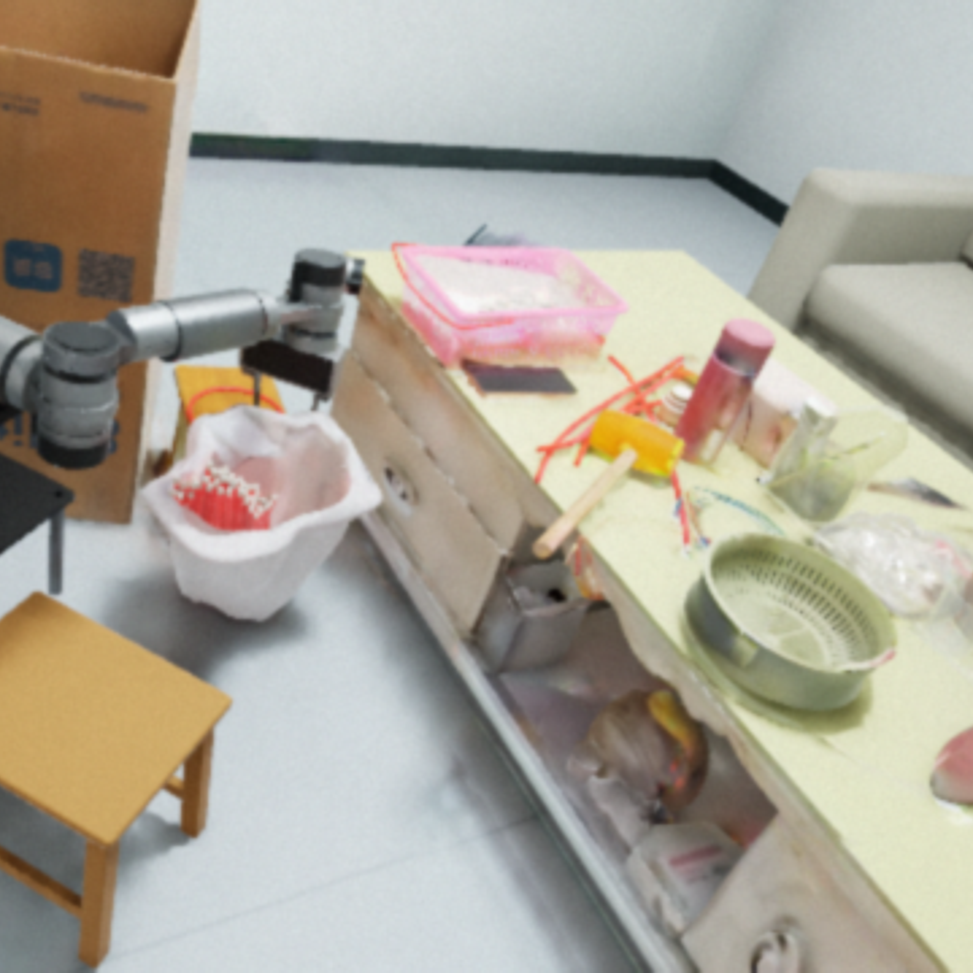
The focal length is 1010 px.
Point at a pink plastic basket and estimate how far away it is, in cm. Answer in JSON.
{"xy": [474, 336], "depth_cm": 148.6}
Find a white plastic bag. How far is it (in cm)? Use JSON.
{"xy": [331, 485], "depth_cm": 160.2}
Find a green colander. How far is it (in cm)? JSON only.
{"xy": [806, 647], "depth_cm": 118.7}
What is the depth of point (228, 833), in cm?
138.3
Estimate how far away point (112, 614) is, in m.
1.643
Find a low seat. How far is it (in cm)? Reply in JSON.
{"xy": [55, 674], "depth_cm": 119.3}
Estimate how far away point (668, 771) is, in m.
1.351
